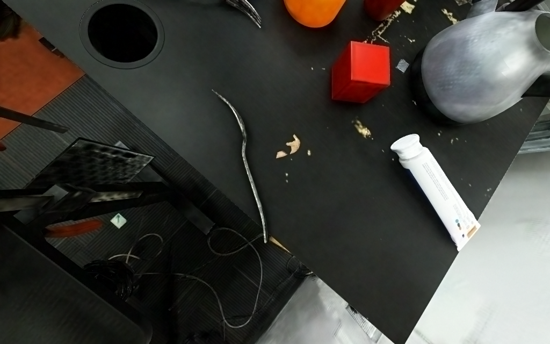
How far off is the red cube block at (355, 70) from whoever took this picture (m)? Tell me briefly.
About 0.188 meters from the camera.
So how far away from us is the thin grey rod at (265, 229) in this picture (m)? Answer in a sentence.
The thin grey rod at (265, 229) sits about 0.195 meters away.
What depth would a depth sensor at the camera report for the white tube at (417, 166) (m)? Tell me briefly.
0.215 meters or so.
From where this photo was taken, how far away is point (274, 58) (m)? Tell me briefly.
0.222 meters.
